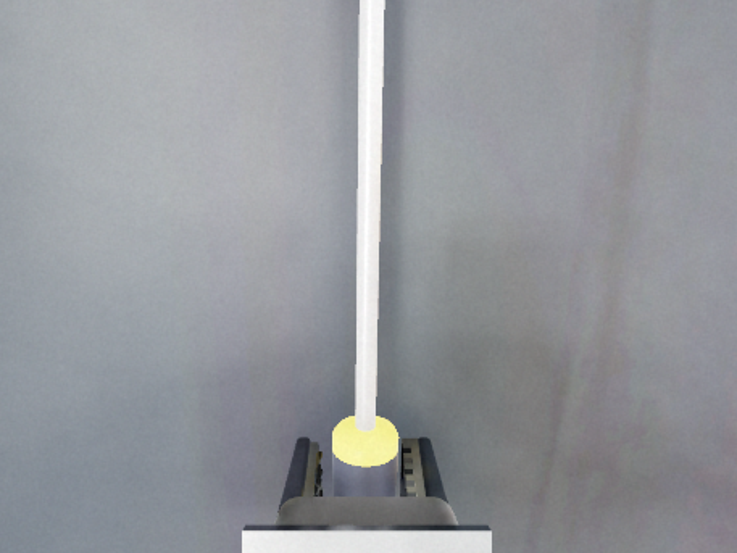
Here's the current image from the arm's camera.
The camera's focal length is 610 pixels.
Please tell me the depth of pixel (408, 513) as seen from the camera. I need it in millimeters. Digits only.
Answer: 76
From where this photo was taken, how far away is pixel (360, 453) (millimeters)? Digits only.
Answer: 136
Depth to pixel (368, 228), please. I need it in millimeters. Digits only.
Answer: 125
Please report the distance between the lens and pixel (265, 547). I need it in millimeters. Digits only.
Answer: 66
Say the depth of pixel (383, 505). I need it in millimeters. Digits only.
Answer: 79
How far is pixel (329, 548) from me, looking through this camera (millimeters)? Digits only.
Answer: 66
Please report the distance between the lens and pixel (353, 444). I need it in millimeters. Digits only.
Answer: 137
